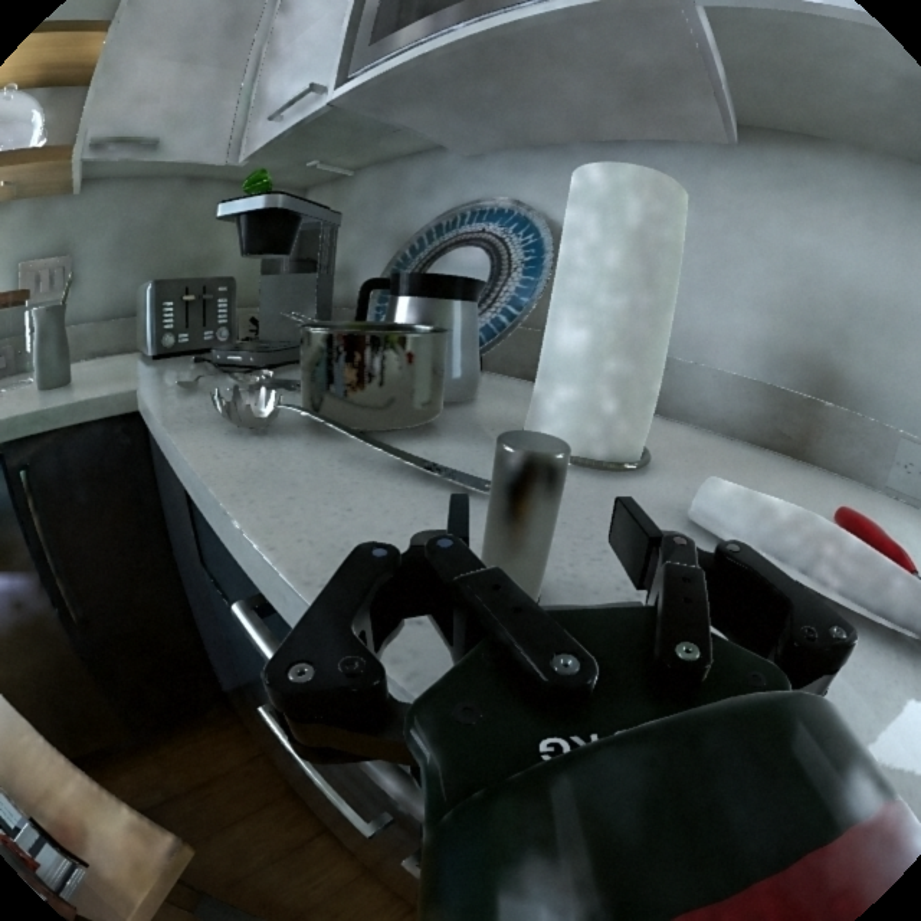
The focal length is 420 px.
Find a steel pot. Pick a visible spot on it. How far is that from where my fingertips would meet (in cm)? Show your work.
Where the fingertips would meet: at (539, 512), depth ~ 16.9 cm
Steel pot: at (379, 392), depth ~ 38.3 cm
Forward = object depth - fingertip depth = 38.3 - 16.9 = 21.4 cm
Right of the fingertips ~ -10.9 cm
Down from the fingertips ~ -8.5 cm
Straight-line distance = sqrt(forward**2 + right**2 + down**2) = sqrt(21.4**2 + (-10.9)**2 + (-8.5)**2) = 25.5 cm
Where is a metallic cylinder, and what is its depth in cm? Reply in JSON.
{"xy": [514, 511], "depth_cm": 16.5}
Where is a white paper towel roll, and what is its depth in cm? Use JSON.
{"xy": [622, 376], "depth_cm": 34.7}
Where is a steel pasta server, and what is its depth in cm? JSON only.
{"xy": [256, 415], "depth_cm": 41.6}
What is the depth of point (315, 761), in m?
0.070
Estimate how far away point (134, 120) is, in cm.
50.0
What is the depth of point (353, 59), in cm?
44.7
